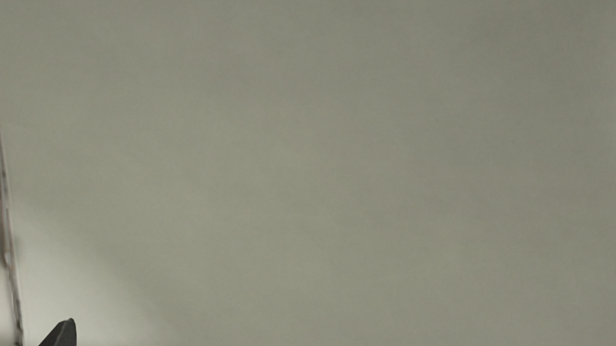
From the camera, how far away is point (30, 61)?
17.4 cm

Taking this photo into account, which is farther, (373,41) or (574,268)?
(574,268)

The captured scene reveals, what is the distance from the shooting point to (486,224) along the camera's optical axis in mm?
186

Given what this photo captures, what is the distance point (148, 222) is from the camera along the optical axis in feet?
0.651

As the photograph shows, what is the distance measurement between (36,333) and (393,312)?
0.100 meters

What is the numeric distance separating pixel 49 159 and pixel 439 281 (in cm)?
9.6

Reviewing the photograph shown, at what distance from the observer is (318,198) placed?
0.187 meters

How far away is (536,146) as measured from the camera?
6.76 inches

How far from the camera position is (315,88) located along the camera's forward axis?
0.556 feet

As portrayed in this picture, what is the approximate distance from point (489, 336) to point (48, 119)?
11.9 centimetres

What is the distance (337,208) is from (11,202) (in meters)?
0.080

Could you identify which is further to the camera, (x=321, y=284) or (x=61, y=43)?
(x=321, y=284)

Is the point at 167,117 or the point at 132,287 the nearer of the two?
the point at 167,117

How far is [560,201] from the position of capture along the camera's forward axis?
0.590 feet

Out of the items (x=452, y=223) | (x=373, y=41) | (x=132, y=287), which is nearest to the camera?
(x=373, y=41)

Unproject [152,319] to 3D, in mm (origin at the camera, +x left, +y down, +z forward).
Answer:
(42, 39, 220)

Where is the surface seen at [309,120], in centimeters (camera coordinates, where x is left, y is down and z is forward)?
(0.0, -1.1, 17.5)

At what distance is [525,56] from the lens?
0.159 meters

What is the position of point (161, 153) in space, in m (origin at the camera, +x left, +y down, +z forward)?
(0.033, -0.004, 0.185)

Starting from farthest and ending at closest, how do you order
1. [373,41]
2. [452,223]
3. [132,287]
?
1. [132,287]
2. [452,223]
3. [373,41]

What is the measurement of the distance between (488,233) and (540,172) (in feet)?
0.067

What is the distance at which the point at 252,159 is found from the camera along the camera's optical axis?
7.20 inches
